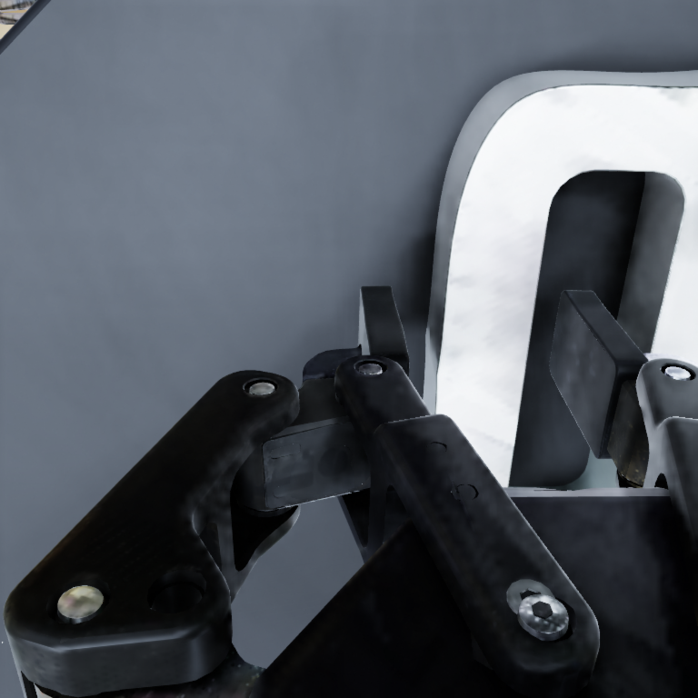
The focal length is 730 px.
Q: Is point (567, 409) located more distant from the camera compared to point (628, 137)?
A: Yes.
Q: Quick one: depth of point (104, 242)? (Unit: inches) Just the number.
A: 6.9
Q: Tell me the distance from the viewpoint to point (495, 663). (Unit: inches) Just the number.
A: 2.9
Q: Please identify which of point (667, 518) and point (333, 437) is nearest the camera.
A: point (667, 518)
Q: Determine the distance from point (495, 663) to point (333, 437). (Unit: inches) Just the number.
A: 2.1
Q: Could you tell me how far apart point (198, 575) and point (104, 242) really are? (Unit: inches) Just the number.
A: 4.5
